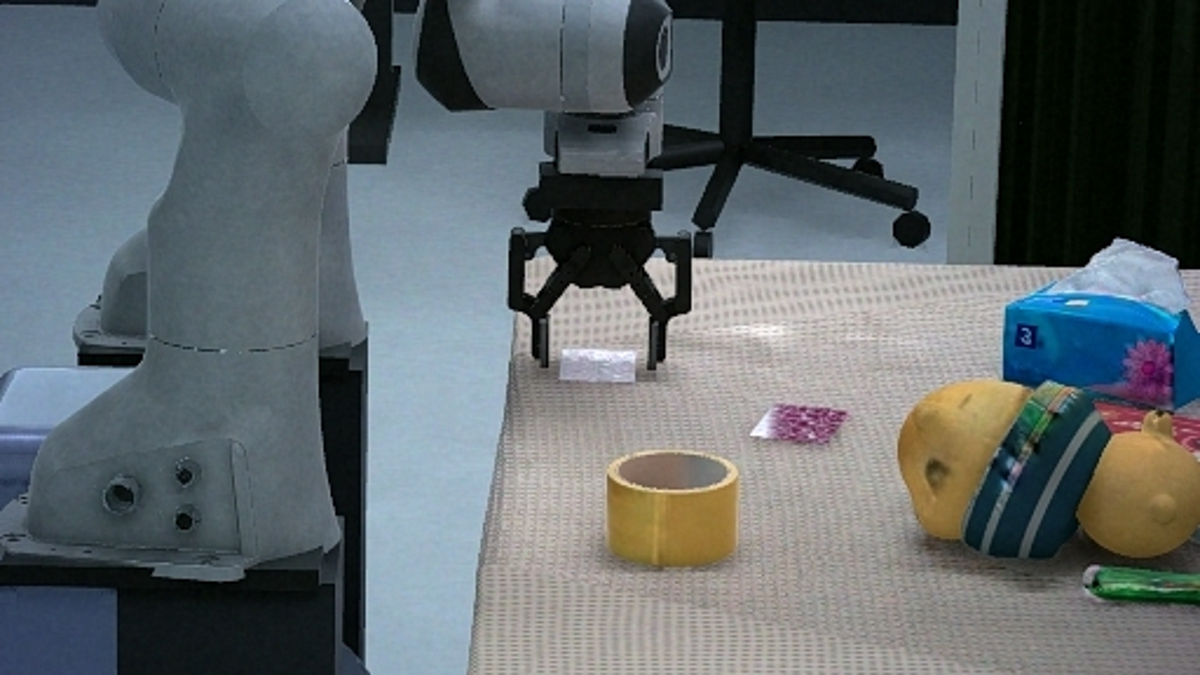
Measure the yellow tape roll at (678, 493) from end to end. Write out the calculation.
Real size: about 8.5 cm
Edges: (607, 508), (738, 508)
Size in the image = 738 - 607 = 131 px
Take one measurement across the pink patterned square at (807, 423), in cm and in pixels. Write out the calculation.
Real size: about 5.7 cm
Edges: (762, 419), (838, 427)
Size in the image = sqrt((838 - 762)^2 + (427 - 419)^2) = 76 px
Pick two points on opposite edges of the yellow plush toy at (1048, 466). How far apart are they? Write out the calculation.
Real size: about 11.7 cm
Edges: (1048, 379), (1048, 557)
Size in the image = 557 - 379 = 178 px
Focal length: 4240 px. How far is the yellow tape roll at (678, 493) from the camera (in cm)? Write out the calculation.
Distance from the camera = focal length * real size / size in the image = 4240 * 8.5 / 131 = 275.1 cm
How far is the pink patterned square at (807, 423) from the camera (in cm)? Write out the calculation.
Distance from the camera = focal length * real size / size in the image = 4240 * 5.7 / 76 = 318.0 cm
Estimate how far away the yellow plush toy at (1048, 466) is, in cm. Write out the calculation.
Distance from the camera = focal length * real size / size in the image = 4240 * 11.7 / 178 = 278.7 cm
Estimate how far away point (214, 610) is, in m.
2.717
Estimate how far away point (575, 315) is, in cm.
335.7
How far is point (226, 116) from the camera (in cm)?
260.9
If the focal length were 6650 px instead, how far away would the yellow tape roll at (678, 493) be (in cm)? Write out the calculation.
Distance from the camera = focal length * real size / size in the image = 6650 * 8.5 / 131 = 431.5 cm
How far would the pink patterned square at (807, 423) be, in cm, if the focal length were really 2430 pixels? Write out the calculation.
Distance from the camera = focal length * real size / size in the image = 2430 * 5.7 / 76 = 182.2 cm
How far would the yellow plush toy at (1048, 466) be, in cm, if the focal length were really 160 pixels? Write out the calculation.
Distance from the camera = focal length * real size / size in the image = 160 * 11.7 / 178 = 10.5 cm
